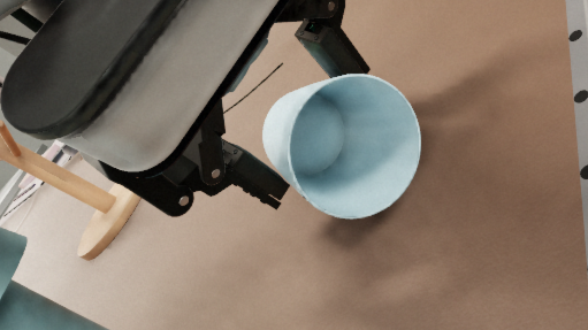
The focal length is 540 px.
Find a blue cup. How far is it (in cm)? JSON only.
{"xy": [341, 139], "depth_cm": 34.4}
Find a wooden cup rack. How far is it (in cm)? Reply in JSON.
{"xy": [115, 206], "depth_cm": 68.8}
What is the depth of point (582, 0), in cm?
25.7
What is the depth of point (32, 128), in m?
0.112
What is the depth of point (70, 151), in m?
1.466
